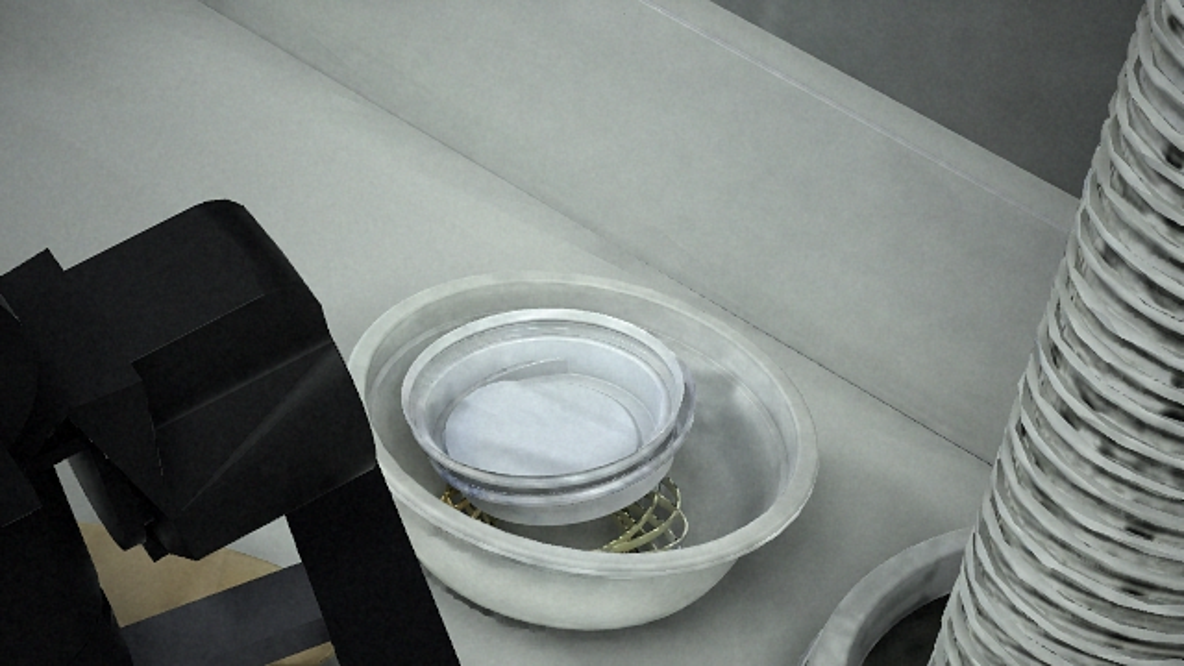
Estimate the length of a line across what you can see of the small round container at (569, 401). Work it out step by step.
Real size ~ 9.2 cm
Edges: (401, 401), (682, 401)
Size in the image = 682 - 401 = 281 px
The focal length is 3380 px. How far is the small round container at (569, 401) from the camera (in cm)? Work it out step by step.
Depth = focal length * real size / size in the image = 3380 * 9.2 / 281 = 110.7 cm
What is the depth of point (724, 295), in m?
1.241
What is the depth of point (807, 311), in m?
1.219
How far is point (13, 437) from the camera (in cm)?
68.4
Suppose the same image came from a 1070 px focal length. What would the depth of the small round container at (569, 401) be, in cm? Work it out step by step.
Depth = focal length * real size / size in the image = 1070 * 9.2 / 281 = 35.0 cm
